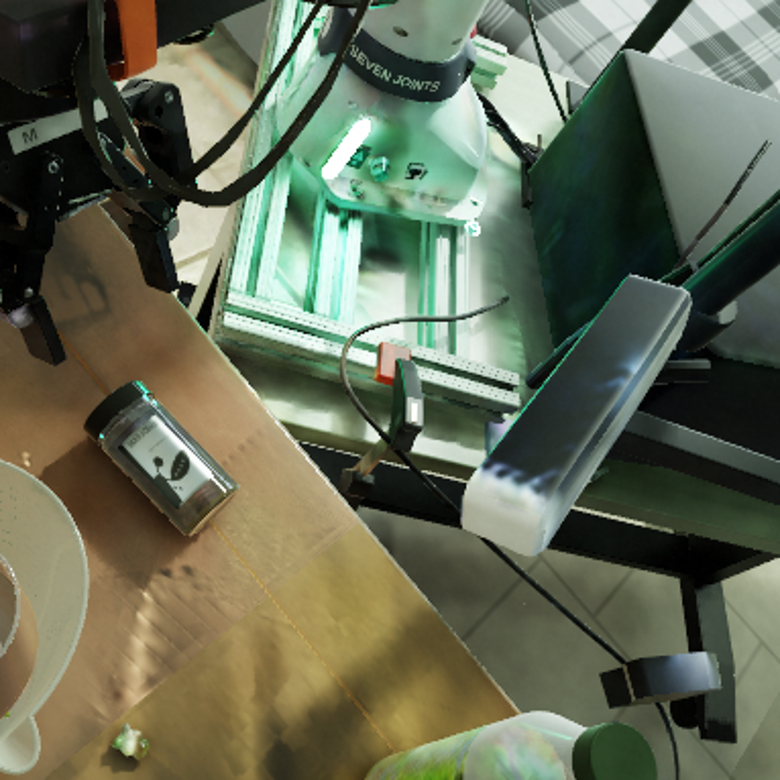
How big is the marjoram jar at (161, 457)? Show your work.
Real size ~ 9.5 cm
Edges: (105, 398), (216, 515)
Size in the image = sqrt((216 - 105)**2 + (515 - 398)**2) = 161 px
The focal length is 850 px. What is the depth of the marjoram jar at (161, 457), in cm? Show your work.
Distance from the camera = focal length * real size / size in the image = 850 * 9.5 / 161 = 50.2 cm
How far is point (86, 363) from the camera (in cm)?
54.8
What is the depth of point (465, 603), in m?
1.595
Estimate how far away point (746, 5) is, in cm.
172.2
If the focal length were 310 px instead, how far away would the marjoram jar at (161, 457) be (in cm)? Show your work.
Distance from the camera = focal length * real size / size in the image = 310 * 9.5 / 161 = 18.3 cm
